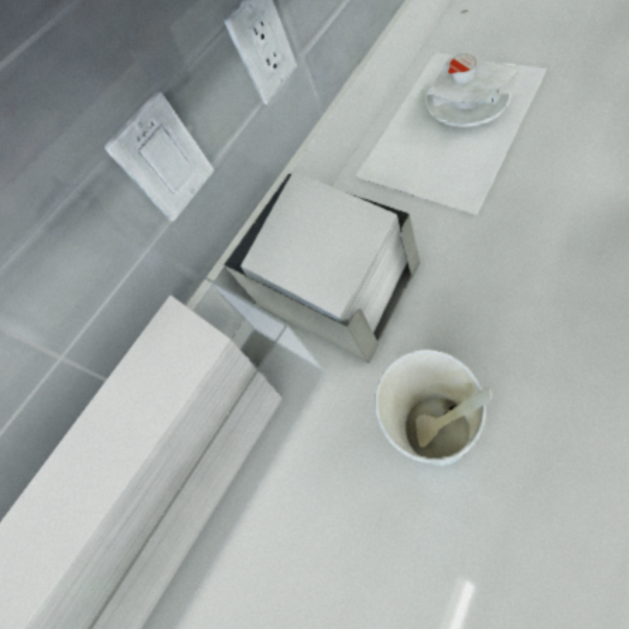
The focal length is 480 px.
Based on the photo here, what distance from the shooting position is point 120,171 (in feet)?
1.288

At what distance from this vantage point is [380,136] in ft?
2.268

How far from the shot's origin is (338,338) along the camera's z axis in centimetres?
54.7

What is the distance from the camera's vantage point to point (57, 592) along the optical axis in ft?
1.324

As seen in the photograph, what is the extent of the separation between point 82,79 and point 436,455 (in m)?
0.461

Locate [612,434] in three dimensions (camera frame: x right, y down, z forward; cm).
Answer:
(27.3, 8.8, 49.5)

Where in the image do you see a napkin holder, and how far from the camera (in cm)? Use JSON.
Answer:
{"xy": [361, 339], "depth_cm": 52.5}

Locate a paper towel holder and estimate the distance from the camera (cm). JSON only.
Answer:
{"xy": [174, 559], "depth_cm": 47.8}

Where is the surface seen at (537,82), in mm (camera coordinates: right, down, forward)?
(333, -357, 646)

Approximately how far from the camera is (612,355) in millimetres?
514

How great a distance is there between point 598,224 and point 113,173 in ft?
1.749

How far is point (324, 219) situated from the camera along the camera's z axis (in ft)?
1.689

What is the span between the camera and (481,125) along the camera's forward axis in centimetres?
64.8

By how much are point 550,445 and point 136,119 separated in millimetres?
480

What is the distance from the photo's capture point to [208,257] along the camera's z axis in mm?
544
